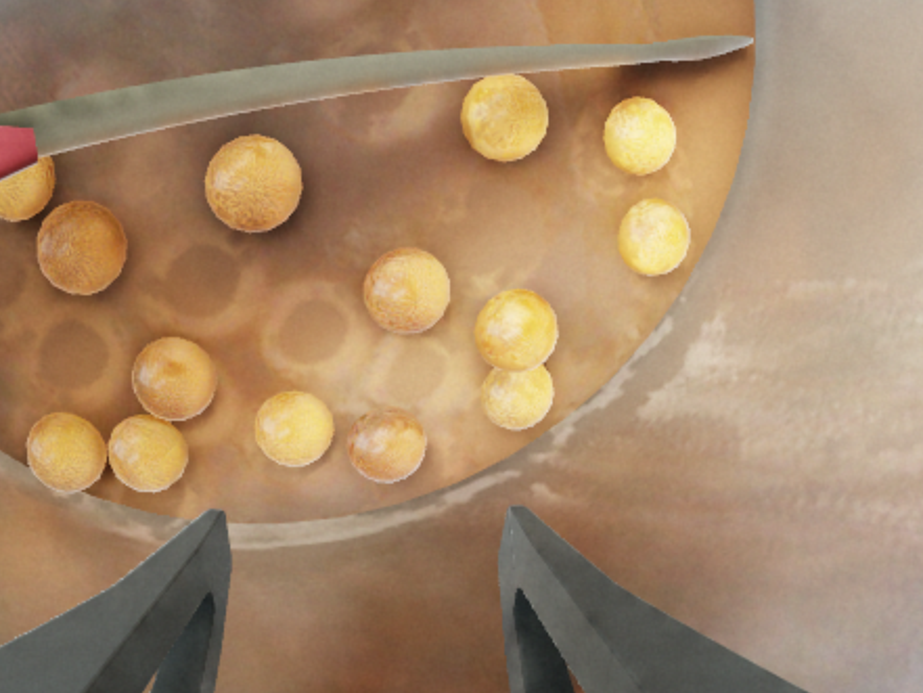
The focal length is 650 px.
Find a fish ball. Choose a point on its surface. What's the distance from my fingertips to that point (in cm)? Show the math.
Where the fingertips would meet: at (364, 536), depth ~ 11.0 cm
Fish ball: at (239, 189), depth ~ 16.6 cm
Forward = object depth - fingertip depth = 16.6 - 11.0 = 5.6 cm
Right of the fingertips ~ -3.6 cm
Down from the fingertips ~ -7.0 cm
Total distance = sqrt(forward**2 + right**2 + down**2) = sqrt(5.6**2 + (-3.6)**2 + (-7.0)**2) = 9.7 cm
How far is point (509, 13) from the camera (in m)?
0.18
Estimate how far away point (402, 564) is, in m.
0.20
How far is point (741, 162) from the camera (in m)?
0.21
